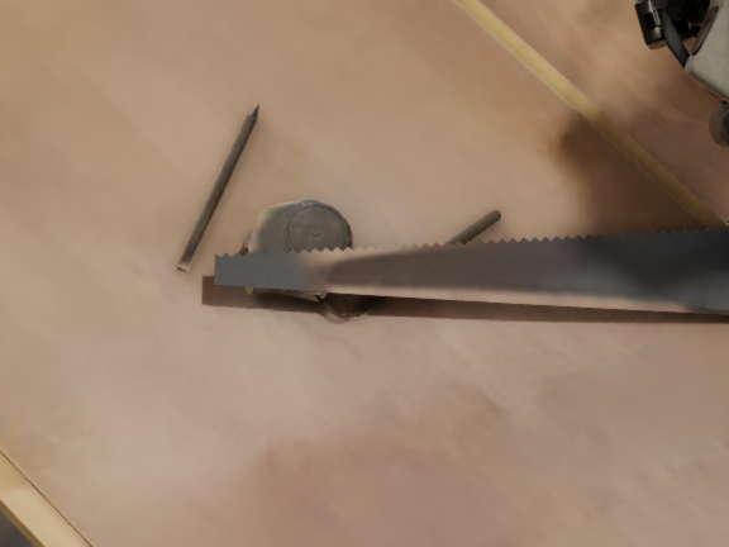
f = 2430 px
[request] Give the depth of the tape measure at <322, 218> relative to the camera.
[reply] 166 centimeters.
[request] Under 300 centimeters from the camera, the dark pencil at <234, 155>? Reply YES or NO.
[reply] YES.
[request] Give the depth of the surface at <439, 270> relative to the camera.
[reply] 165 centimeters.
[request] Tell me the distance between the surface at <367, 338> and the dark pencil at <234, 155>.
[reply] 16 centimeters.
